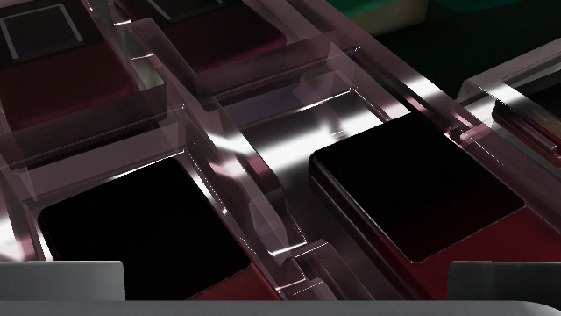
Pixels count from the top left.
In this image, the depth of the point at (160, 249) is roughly 7.1 in.
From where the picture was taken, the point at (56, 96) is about 9.4 in away.
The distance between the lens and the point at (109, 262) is 3.9 in.
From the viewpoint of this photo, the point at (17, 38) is 10.7 in away.
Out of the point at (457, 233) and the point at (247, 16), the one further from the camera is the point at (247, 16).
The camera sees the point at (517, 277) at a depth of 3.1 in.
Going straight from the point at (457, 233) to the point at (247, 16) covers 6.2 in.
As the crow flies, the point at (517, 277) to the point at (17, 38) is 10.3 in.
